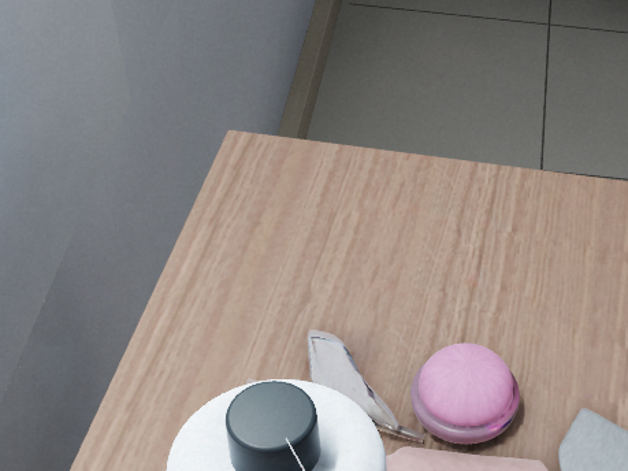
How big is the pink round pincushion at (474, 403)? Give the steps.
True size ≈ 6.4 cm
Opposite edges: (429, 358), (502, 431)
Size in the image = √((502 - 429)² + (431 - 358)²) = 103 px
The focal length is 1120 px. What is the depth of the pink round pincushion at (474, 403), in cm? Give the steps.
Depth = focal length × true size / size in the image = 1120 × 6.4 / 103 = 69.6 cm
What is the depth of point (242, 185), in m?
0.832
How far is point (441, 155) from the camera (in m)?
1.997
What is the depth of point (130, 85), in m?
1.111
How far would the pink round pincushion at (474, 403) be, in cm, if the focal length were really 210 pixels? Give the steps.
Depth = focal length × true size / size in the image = 210 × 6.4 / 103 = 13.0 cm
